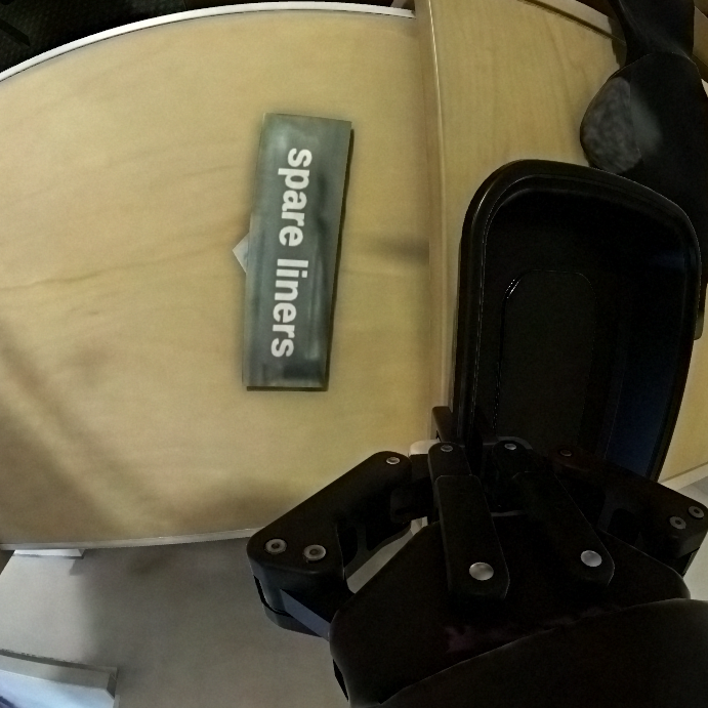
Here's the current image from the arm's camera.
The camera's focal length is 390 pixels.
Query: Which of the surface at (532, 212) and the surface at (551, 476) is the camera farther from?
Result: The surface at (532, 212)
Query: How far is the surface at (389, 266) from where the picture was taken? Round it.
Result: 9 inches
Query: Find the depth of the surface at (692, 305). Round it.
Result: 6 inches
